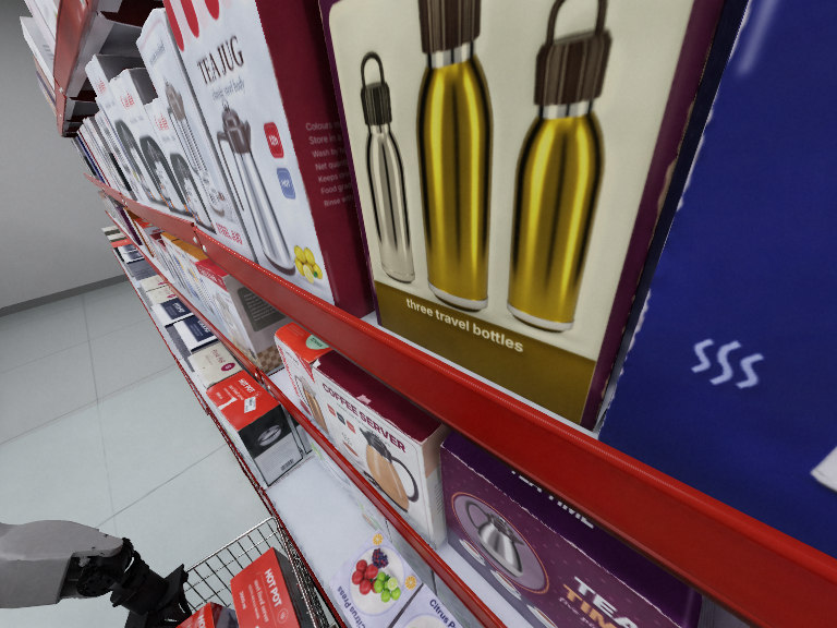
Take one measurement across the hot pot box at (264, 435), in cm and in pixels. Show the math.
Physical size ≈ 30.8 cm
Edge pixels: (230, 376), (286, 473)
Size in the image = √((286 − 230)² + (473 − 376)²) = 112 px
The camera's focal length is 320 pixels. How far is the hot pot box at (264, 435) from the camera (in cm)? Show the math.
Depth = focal length × physical size ÷ size in the image = 320 × 30.8 ÷ 112 = 88.0 cm
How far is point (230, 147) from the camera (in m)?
0.270
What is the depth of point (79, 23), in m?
0.469
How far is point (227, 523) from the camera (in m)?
1.506
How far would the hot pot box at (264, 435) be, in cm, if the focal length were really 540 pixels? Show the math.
Depth = focal length × physical size ÷ size in the image = 540 × 30.8 ÷ 112 = 148.5 cm
